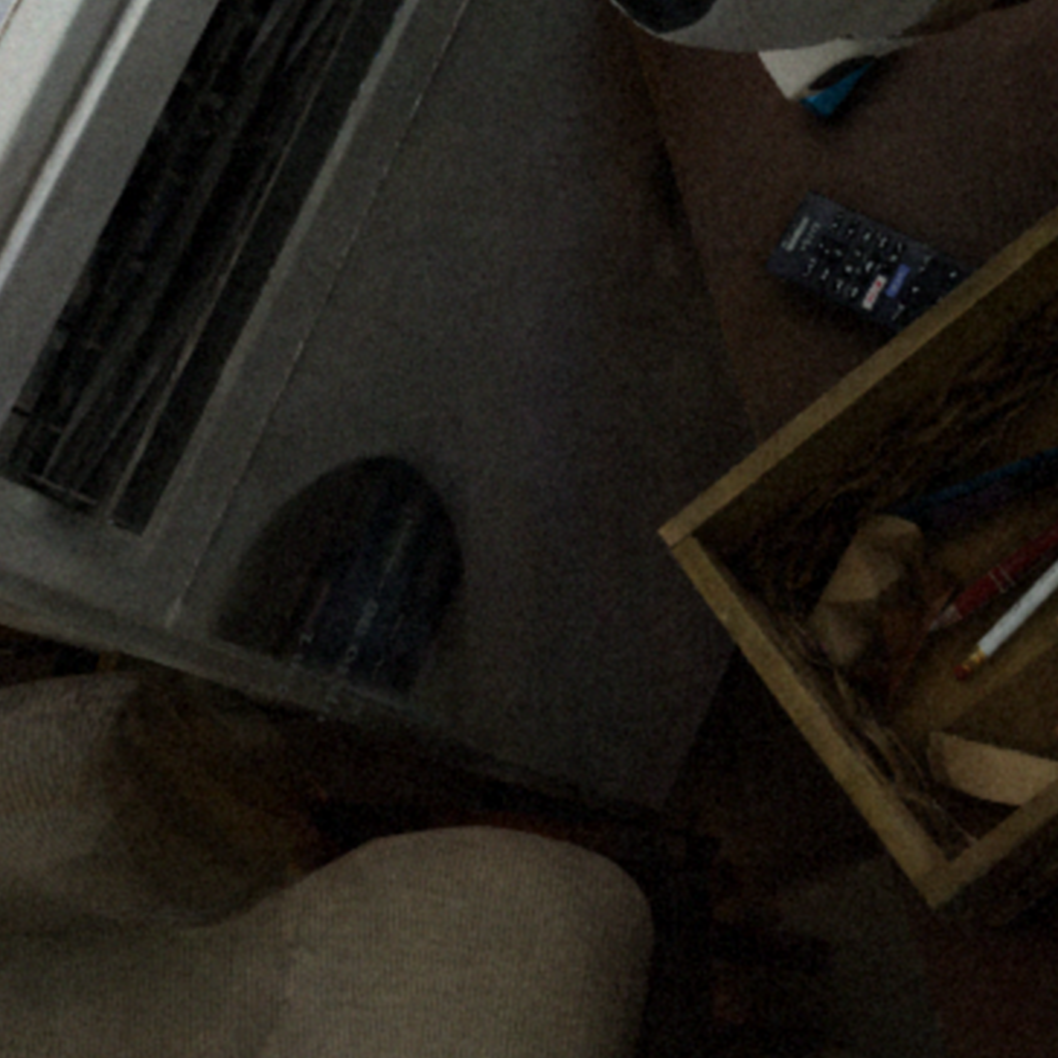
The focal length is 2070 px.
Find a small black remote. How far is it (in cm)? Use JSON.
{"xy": [896, 297], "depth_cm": 96.4}
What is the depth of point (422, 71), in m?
1.018
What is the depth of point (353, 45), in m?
1.002
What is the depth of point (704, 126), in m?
1.047
